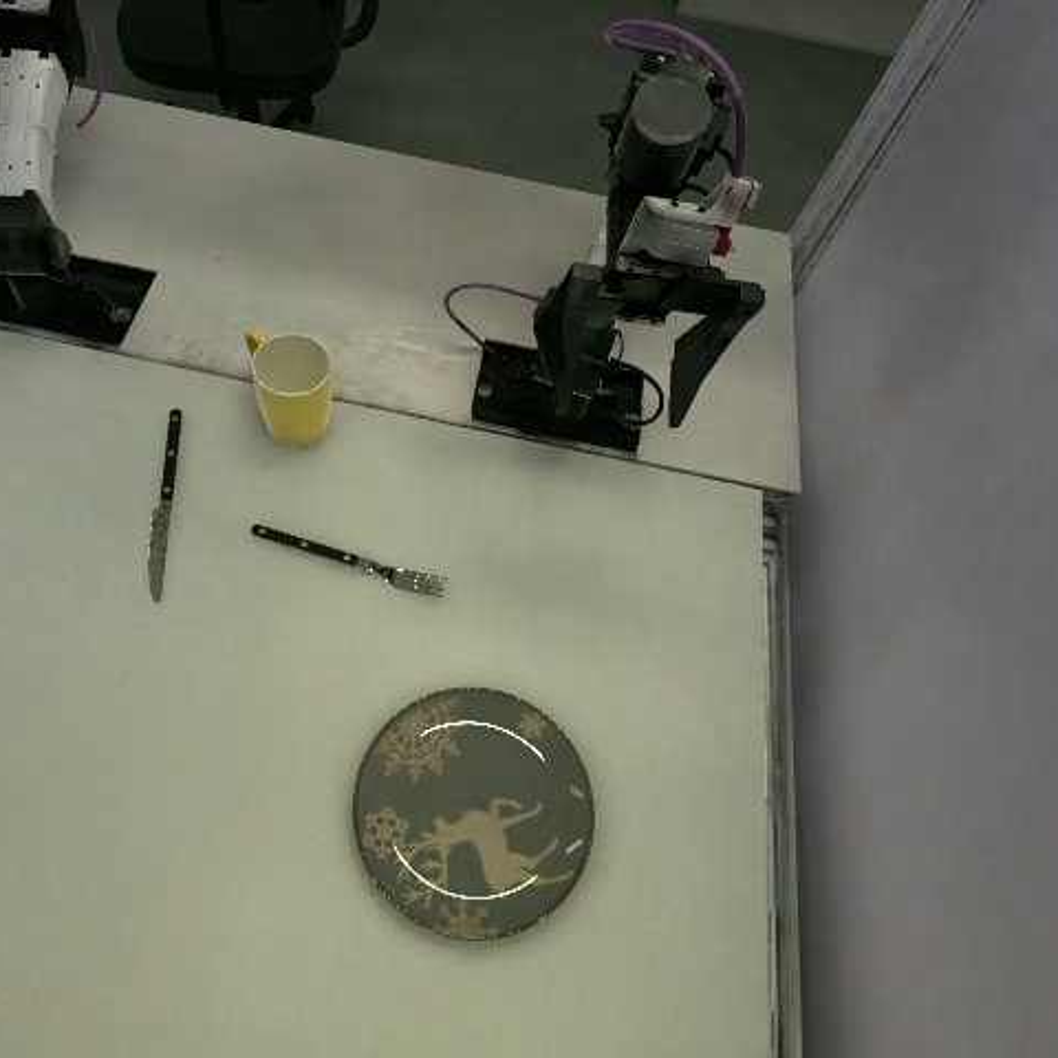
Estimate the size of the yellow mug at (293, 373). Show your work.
Physical size ≈ 11.8 cm
Edge pixels: (285, 333), (307, 442)
Size in the image = √((307 − 285)² + (442 − 333)²) = 111 px
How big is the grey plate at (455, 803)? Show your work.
Physical size ≈ 21.5 cm
Edge pixels: (473, 687), (473, 941)
Size in the image = 941 − 687 = 254 px
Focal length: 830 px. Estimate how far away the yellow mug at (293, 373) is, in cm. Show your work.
Distance = focal length × physical size ÷ size in the image = 830 × 11.8 ÷ 111 = 88.2 cm
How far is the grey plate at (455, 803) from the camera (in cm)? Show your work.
Distance = focal length × physical size ÷ size in the image = 830 × 21.5 ÷ 254 = 70.3 cm
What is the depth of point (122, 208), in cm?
106.0
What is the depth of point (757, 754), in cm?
80.4
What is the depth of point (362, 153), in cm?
115.6
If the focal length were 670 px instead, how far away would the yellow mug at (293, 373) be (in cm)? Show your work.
Distance = focal length × physical size ÷ size in the image = 670 × 11.8 ÷ 111 = 71.2 cm
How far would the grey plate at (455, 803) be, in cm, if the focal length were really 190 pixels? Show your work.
Distance = focal length × physical size ÷ size in the image = 190 × 21.5 ÷ 254 = 16.1 cm
